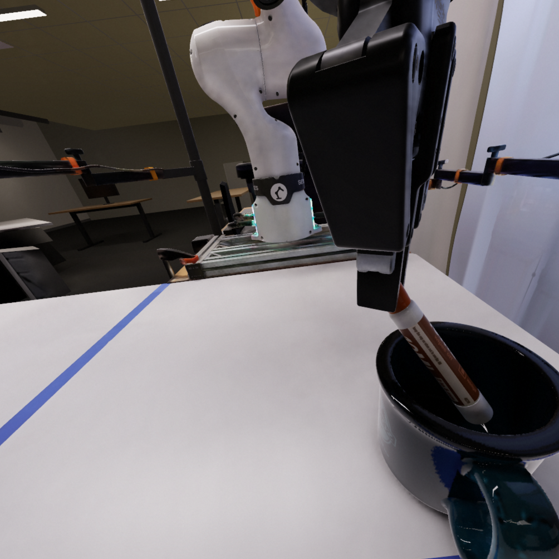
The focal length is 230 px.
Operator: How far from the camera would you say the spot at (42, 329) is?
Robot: 49.6 cm
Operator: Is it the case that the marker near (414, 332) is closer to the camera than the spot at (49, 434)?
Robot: Yes
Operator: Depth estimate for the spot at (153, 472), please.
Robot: 20.0 cm
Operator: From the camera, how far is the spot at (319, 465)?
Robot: 17.3 cm
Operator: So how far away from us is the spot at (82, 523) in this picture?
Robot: 17.8 cm
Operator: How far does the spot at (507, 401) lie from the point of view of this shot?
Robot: 13.7 cm
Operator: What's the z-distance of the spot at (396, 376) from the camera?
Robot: 17.4 cm
